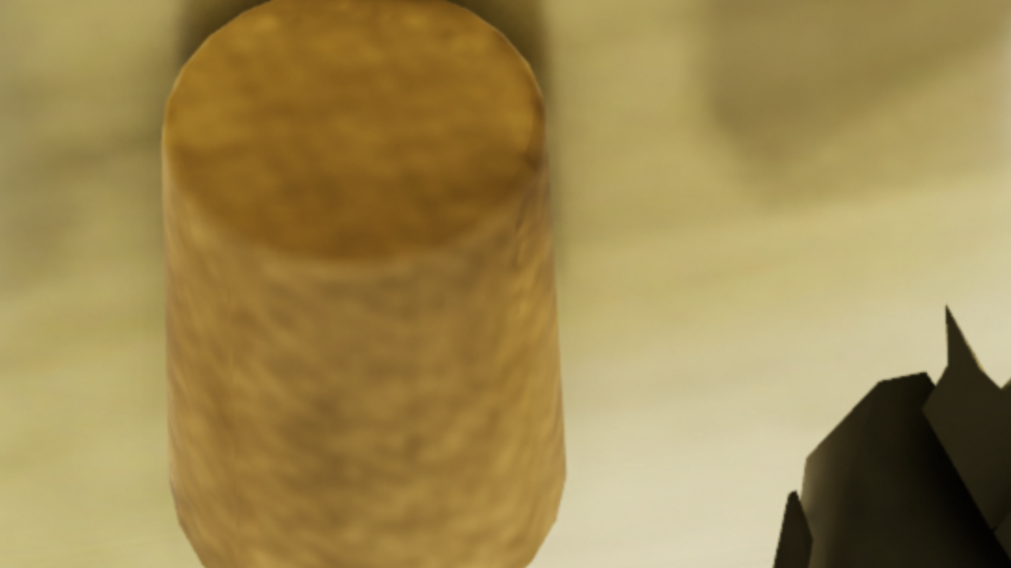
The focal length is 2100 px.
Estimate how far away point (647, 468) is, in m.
0.15
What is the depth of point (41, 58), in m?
0.11
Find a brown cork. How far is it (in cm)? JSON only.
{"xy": [321, 278], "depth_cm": 9.2}
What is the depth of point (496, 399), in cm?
10.2
